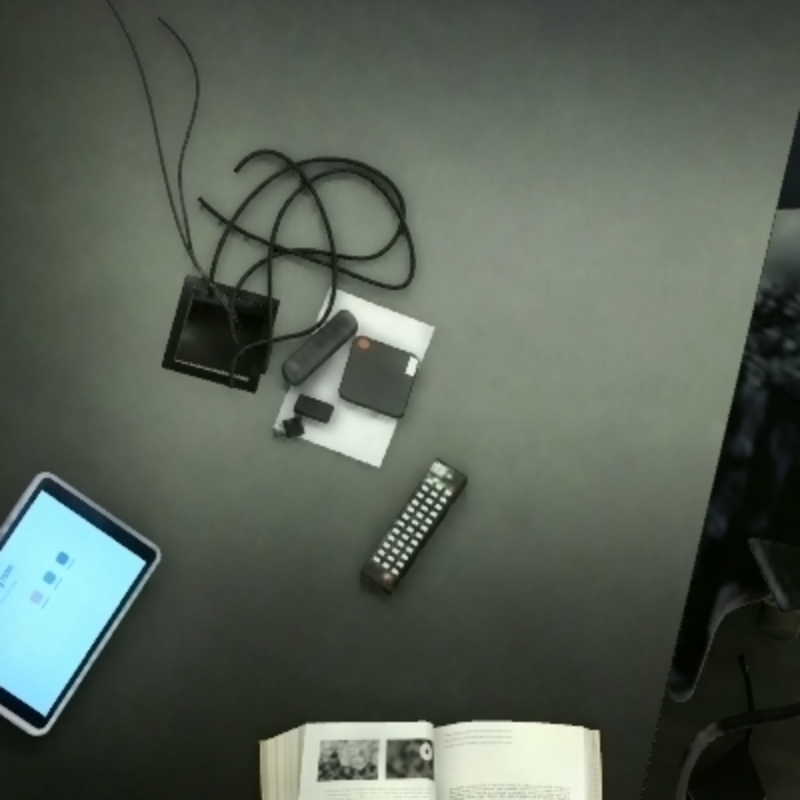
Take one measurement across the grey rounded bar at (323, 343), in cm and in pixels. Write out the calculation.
True size ≈ 11.5 cm
Edges: (285, 379), (353, 317)
Size in the image = √((353 − 285)² + (379 − 317)²) = 92 px
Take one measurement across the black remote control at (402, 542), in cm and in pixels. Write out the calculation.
True size ≈ 17.2 cm
Edges: (374, 585), (453, 468)
Size in the image = √((453 − 374)² + (585 − 468)²) = 141 px
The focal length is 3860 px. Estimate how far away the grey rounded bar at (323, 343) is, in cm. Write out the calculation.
Distance = focal length × true size ÷ size in the image = 3860 × 11.5 ÷ 92 = 482.5 cm
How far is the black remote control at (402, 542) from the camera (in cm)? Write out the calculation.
Distance = focal length × true size ÷ size in the image = 3860 × 17.2 ÷ 141 = 470.9 cm
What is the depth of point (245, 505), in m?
4.557
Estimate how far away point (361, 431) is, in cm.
459.9
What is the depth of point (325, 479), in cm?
457.7
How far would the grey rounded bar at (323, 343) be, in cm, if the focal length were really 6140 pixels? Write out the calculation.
Distance = focal length × true size ÷ size in the image = 6140 × 11.5 ÷ 92 = 767.5 cm
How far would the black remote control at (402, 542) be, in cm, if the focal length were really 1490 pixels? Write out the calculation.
Distance = focal length × true size ÷ size in the image = 1490 × 17.2 ÷ 141 = 181.8 cm
